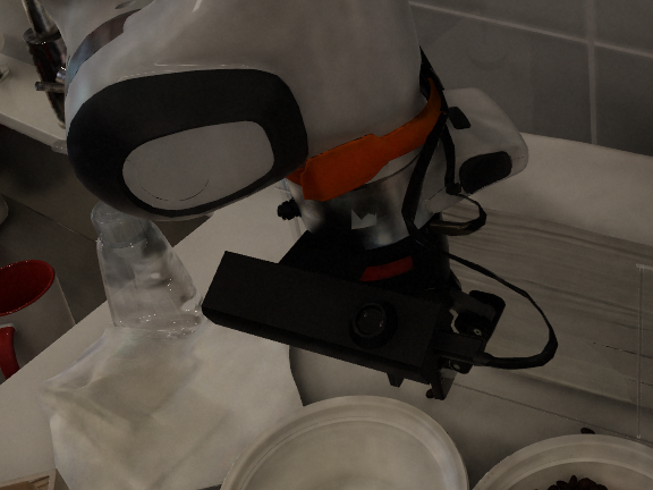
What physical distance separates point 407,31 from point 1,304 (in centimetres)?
72.0

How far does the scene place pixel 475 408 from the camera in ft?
2.24

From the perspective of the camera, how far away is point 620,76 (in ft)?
2.09

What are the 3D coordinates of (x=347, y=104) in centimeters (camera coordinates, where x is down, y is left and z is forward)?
(-6.6, -1.0, 45.1)

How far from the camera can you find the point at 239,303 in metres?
0.52

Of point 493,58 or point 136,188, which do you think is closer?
point 136,188

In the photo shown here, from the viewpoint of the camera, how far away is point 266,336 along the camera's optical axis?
0.52 m

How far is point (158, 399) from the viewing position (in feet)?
2.42

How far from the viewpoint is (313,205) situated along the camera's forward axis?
51.0cm

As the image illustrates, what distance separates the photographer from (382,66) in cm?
44.7

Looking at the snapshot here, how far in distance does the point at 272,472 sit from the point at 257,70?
30.6 cm

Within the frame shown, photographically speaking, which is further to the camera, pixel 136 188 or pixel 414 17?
pixel 414 17

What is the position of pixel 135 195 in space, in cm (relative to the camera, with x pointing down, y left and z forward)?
(-2.3, 8.8, 45.4)

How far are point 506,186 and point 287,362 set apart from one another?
0.23 meters

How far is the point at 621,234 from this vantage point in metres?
0.56

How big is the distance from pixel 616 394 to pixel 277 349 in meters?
0.25

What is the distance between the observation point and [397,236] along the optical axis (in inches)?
20.33

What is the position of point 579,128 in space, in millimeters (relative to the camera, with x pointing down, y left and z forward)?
(-85, -185, 691)

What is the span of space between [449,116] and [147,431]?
33.1 centimetres

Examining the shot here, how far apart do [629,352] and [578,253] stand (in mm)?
87
